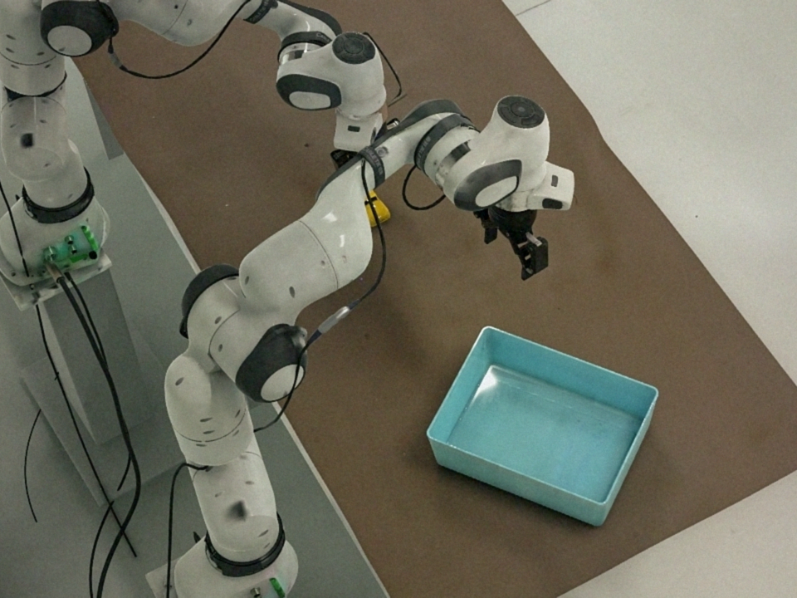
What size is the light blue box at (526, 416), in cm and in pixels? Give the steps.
True size ≈ 33.3 cm
Endpoints: (450, 387), (633, 459)
Size in the image = sqrt((633 - 450)^2 + (459 - 387)^2) = 197 px
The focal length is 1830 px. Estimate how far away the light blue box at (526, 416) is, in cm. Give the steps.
Depth = focal length * true size / size in the image = 1830 * 33.3 / 197 = 309.3 cm
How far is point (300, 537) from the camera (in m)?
3.816
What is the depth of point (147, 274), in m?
4.192
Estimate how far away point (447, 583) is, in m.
2.935
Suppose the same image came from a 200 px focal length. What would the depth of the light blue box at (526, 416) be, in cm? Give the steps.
Depth = focal length * true size / size in the image = 200 * 33.3 / 197 = 33.8 cm
